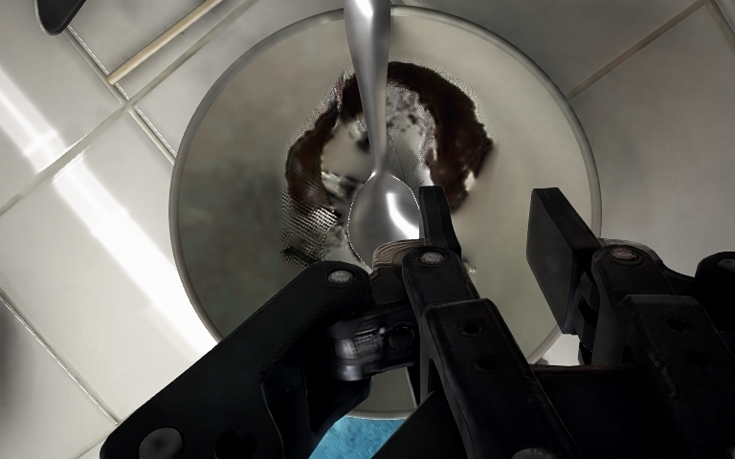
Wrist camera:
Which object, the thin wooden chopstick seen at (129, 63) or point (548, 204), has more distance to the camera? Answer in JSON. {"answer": "thin wooden chopstick seen at (129, 63)"}
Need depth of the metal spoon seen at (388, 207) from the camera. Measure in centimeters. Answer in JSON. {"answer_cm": 26.5}
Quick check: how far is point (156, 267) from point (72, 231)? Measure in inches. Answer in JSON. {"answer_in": 1.6}
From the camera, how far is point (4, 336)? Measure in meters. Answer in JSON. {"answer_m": 0.302}
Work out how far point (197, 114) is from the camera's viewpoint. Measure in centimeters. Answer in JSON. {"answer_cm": 20.5}
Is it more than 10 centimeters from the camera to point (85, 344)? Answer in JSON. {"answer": true}
